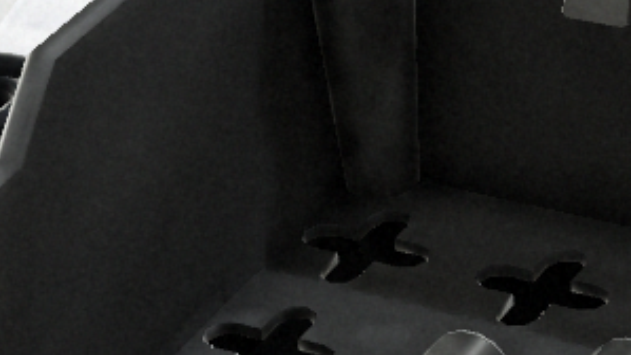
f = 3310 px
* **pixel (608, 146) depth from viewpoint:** 45.5 cm.
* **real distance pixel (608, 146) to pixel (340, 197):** 4.2 cm.
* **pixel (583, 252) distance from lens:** 45.5 cm.
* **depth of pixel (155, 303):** 43.8 cm.
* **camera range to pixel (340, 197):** 47.3 cm.
